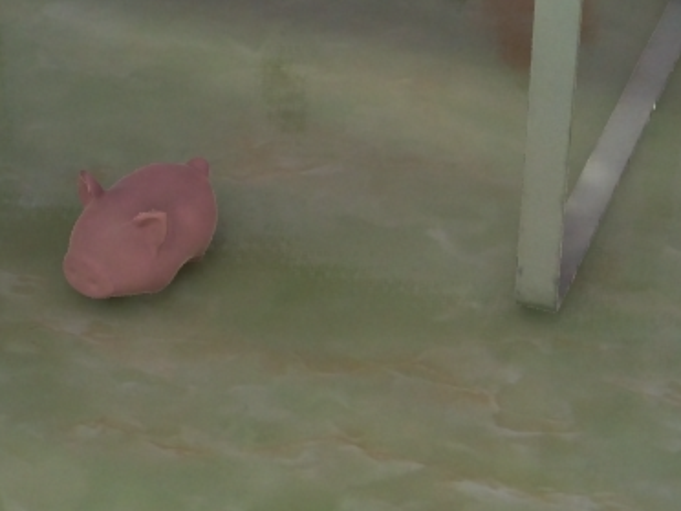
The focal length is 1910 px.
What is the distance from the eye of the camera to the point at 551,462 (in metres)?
0.473

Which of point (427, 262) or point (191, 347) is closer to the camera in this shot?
point (191, 347)

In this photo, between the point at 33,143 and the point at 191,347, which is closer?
the point at 191,347

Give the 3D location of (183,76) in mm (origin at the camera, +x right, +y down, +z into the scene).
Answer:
(-51, -59, 628)

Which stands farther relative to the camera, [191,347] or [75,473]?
[191,347]

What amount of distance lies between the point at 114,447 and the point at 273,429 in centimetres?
4.0

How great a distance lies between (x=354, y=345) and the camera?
51.1cm

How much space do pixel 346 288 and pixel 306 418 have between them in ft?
0.189

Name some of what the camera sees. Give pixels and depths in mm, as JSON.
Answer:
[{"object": "pink plastic toy pig", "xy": [149, 202], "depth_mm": 519}]

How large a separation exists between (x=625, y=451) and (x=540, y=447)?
0.021 m

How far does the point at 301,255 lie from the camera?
0.545 m

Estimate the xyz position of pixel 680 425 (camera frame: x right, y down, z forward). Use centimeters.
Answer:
(8.7, 4.3, 48.6)

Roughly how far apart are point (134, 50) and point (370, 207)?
0.399ft

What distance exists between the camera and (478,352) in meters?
0.509

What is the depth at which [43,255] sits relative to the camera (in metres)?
0.543

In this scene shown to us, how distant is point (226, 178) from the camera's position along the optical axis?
57.8 cm

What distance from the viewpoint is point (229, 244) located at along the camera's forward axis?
549 mm

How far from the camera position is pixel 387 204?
568 mm
